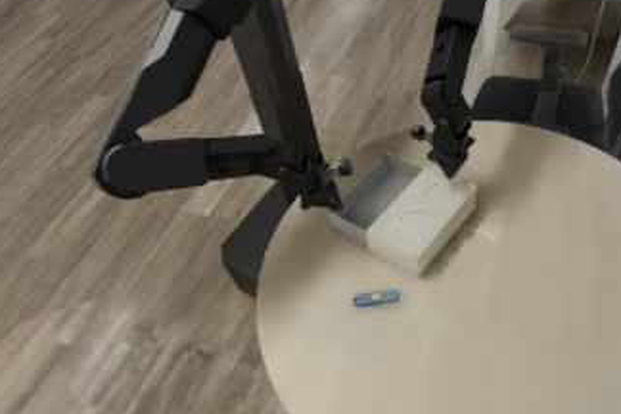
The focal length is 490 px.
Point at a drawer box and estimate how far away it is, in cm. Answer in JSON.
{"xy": [418, 223], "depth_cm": 111.3}
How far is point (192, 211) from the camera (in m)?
2.312
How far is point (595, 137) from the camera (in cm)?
165.0
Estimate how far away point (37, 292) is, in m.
2.147
